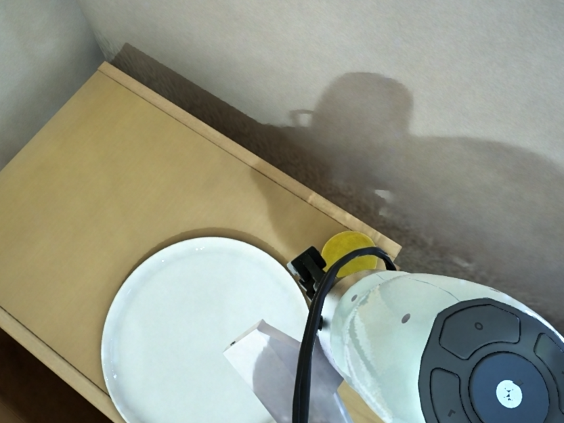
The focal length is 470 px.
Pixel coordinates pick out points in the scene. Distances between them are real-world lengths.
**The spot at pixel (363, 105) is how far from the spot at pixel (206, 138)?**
0.239 meters

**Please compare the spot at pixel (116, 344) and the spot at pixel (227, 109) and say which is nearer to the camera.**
The spot at pixel (116, 344)

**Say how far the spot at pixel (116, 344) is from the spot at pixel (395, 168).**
0.453 meters

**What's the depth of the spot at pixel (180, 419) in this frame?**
0.565 meters

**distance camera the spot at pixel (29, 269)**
0.625 meters

